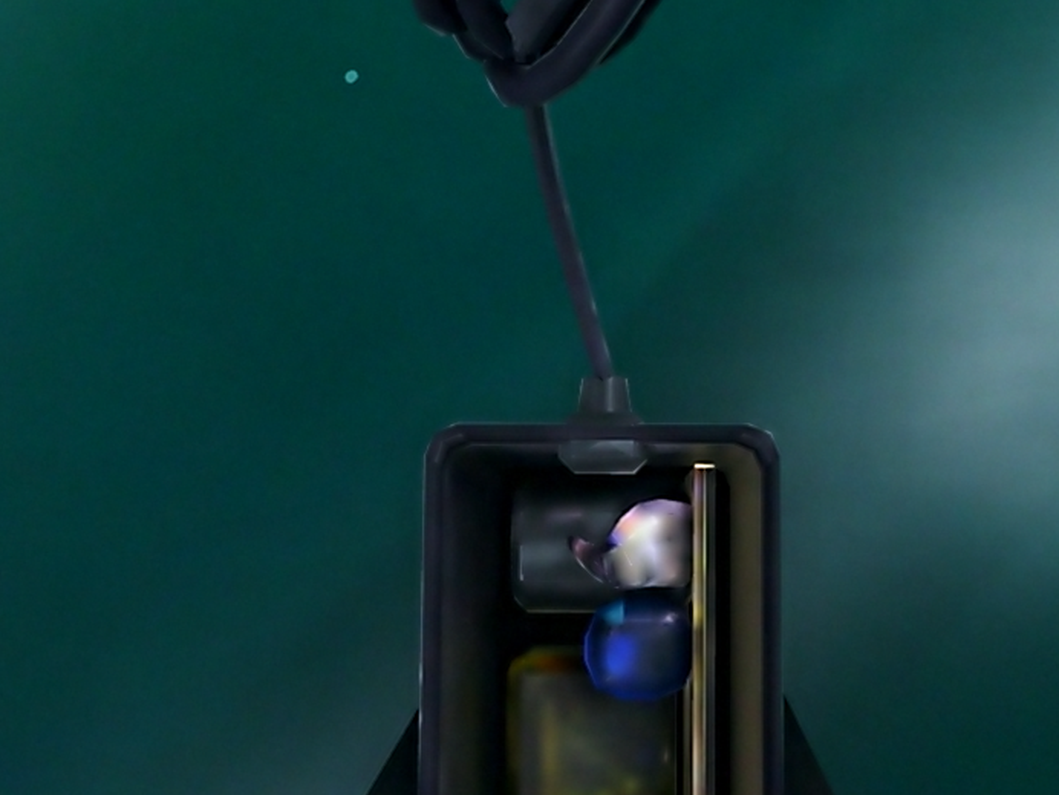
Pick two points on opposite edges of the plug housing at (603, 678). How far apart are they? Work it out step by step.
Actual span ~ 2.6 cm
Opposite edges: (419, 678), (783, 678)
Span in pixels = 783 - 419 = 364 px
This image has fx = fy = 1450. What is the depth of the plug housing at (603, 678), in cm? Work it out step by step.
Depth = focal length * actual span / span in pixels = 1450 * 2.6 / 364 = 10.4 cm
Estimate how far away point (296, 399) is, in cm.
16.8
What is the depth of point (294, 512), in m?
0.167
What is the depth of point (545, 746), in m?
0.118
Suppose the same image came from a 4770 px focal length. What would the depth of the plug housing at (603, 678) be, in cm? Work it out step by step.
Depth = focal length * actual span / span in pixels = 4770 * 2.6 / 364 = 34.1 cm
